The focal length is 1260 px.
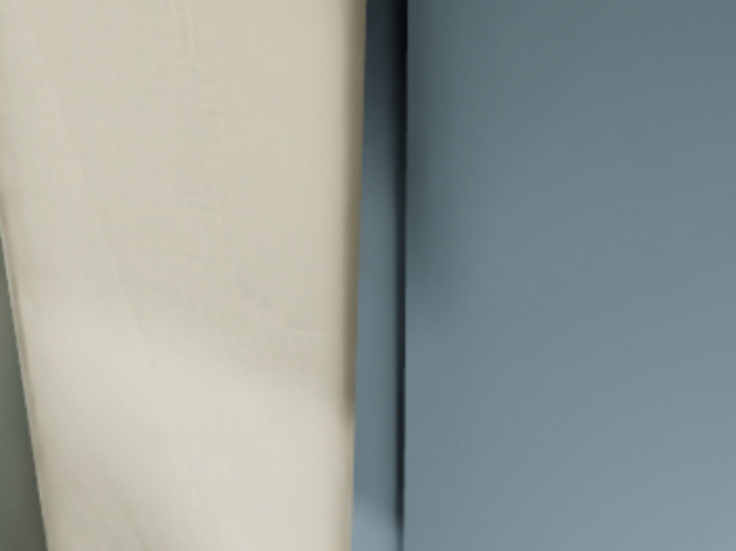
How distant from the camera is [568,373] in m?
0.100

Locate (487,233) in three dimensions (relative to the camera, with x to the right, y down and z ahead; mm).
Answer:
(9, -3, 97)

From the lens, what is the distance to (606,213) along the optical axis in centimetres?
9.3

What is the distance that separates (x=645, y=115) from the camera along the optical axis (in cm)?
8.8

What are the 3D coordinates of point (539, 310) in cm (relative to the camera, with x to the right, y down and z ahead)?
(1.3, 0.3, 9.8)

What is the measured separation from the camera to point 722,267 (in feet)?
0.300

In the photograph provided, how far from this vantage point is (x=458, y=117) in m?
0.093

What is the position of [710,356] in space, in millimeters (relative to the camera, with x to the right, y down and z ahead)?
(26, 6, 95)

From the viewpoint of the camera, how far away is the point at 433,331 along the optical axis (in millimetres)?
102

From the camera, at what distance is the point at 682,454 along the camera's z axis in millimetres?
100

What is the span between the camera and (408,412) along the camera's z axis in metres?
0.107

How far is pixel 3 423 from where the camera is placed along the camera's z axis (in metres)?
0.132

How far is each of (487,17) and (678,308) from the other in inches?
1.04
